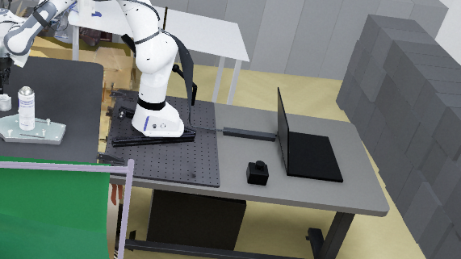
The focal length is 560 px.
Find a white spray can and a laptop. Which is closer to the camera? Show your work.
White spray can: pixel (25, 110), depth ≈ 222.2 cm
Laptop: pixel (315, 149), depth ≈ 254.7 cm
Depths: 222.2 < 254.7
Answer: white spray can
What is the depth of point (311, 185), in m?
2.356
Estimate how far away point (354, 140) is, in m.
2.706
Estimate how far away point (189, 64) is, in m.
2.265
